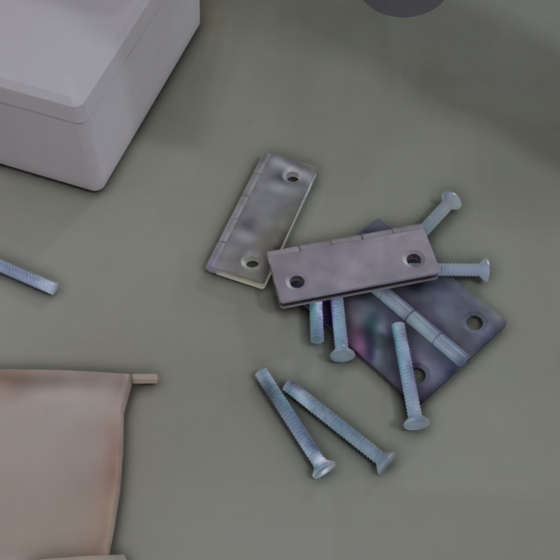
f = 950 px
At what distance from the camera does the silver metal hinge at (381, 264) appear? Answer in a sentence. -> From where the picture was taken, the silver metal hinge at (381, 264) is about 268 mm away.
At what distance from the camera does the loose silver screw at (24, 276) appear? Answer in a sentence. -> From where the picture was taken, the loose silver screw at (24, 276) is about 274 mm away.
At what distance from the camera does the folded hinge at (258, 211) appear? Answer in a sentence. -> From where the picture was taken, the folded hinge at (258, 211) is about 287 mm away.
